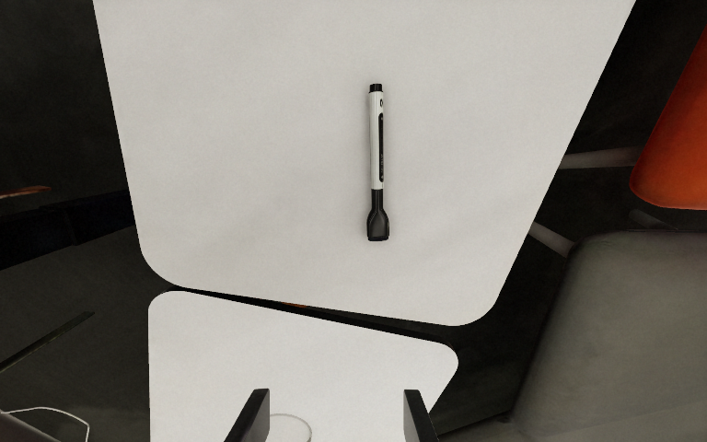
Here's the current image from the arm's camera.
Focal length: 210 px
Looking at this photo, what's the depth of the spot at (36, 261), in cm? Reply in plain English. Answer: The spot at (36, 261) has a depth from the camera of 90.1 cm.
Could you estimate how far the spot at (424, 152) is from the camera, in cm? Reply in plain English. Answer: The scene depth at the spot at (424, 152) is 17.2 cm.
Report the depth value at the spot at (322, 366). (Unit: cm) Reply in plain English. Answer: The camera sees the spot at (322, 366) at a depth of 25.2 cm.
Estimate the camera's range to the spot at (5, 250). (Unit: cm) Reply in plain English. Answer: The range from the camera to the spot at (5, 250) is 31.4 cm.
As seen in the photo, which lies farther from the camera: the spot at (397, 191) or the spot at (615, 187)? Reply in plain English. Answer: Comparing the spot at (397, 191) with the spot at (615, 187), the object at greater depth is the spot at (615, 187).
